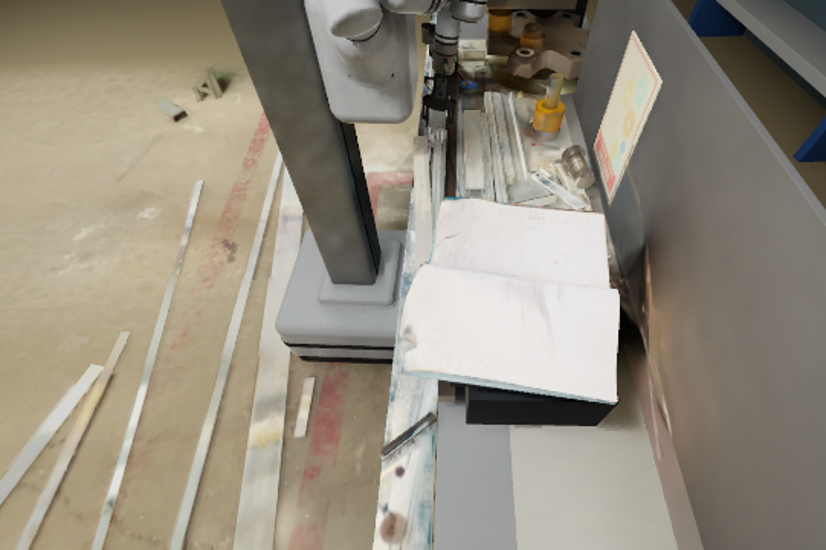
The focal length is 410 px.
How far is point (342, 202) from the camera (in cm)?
112.6
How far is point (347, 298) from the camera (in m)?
1.42
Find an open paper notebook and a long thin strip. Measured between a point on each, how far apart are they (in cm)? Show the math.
Open paper notebook: at (513, 269), depth ≈ 72.4 cm
Long thin strip: at (187, 511), depth ≈ 133.0 cm
Gap in the image plane ≈ 123.5 cm
Depth gap = 133.0 - 72.4 = 60.6 cm
Straight-line distance = √(gap in the image plane² + depth gap²) = √(123.5² + 60.6²) = 137.6 cm
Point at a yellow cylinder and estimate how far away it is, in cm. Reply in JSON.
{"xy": [548, 132], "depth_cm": 116.1}
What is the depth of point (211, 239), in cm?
203.0
